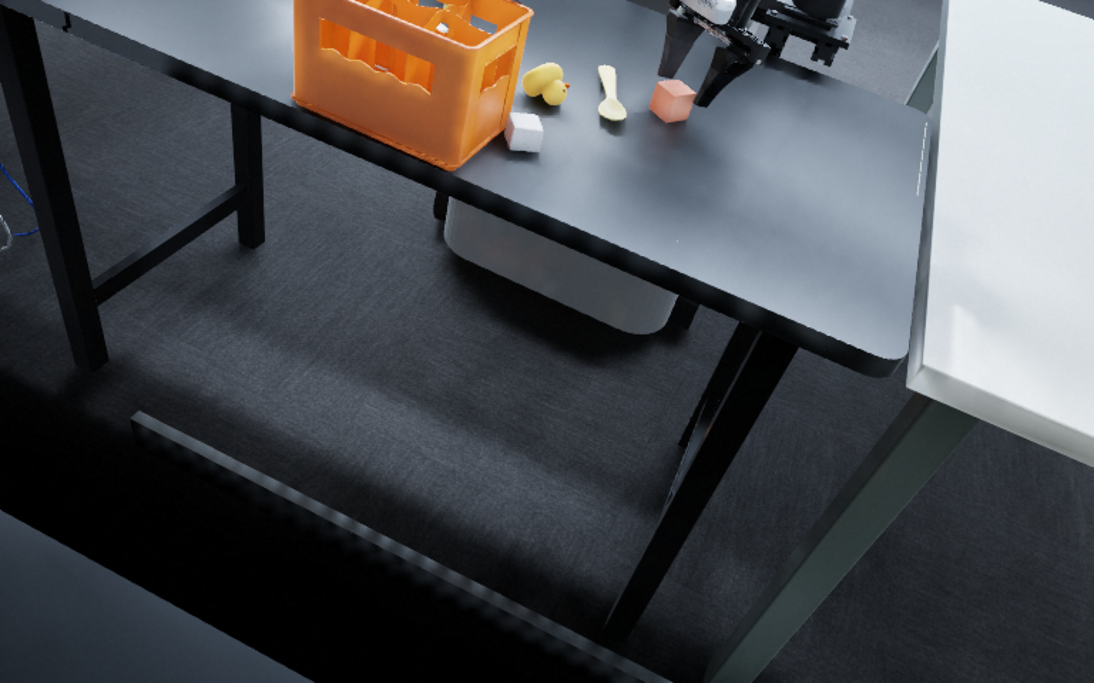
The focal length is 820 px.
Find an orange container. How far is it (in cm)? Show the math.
Position in the image: (456, 93)
Edges: (293, 85), (515, 85)
Size in the image = 515 - 293 = 222 px
True size ~ 21.9 cm
Distance from the camera = focal length * true size / size in the image = 820 * 21.9 / 222 = 80.9 cm
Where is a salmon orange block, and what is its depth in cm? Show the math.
Position in the image: (677, 108)
Edges: (665, 122), (679, 79)
Size in the image = sqrt((679 - 665)**2 + (122 - 79)**2) = 45 px
True size ~ 5.7 cm
Distance from the camera = focal length * true size / size in the image = 820 * 5.7 / 45 = 103.9 cm
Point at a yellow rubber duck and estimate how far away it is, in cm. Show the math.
Position in the image: (554, 86)
Edges: (537, 68), (555, 104)
Size in the image = sqrt((555 - 537)**2 + (104 - 68)**2) = 40 px
True size ~ 4.4 cm
Distance from the camera = focal length * true size / size in the image = 820 * 4.4 / 40 = 90.2 cm
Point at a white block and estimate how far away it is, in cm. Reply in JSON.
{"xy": [532, 128], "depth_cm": 83.8}
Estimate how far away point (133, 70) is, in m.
2.158
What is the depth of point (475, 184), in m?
0.791
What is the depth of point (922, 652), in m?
1.377
